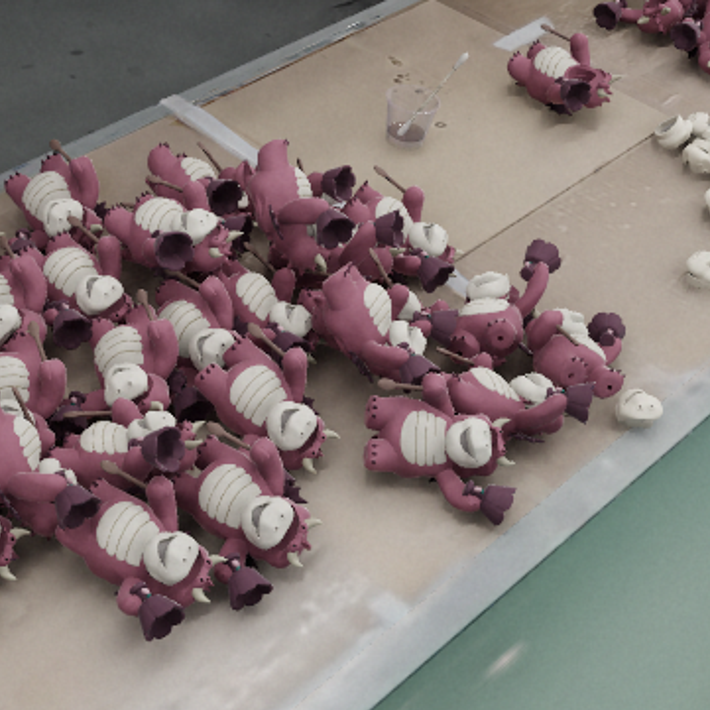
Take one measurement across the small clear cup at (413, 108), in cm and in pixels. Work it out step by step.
Physical size: about 4.6 cm
Edges: (413, 85), (413, 151)
Size in the image = 151 - 85 = 66 px
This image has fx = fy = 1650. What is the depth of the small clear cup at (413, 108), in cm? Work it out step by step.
Distance = focal length * physical size / size in the image = 1650 * 4.6 / 66 = 115.0 cm
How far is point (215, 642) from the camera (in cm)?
78.8
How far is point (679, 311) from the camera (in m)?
1.038
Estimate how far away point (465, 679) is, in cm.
79.6
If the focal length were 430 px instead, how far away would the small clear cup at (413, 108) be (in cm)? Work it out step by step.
Distance = focal length * physical size / size in the image = 430 * 4.6 / 66 = 30.0 cm
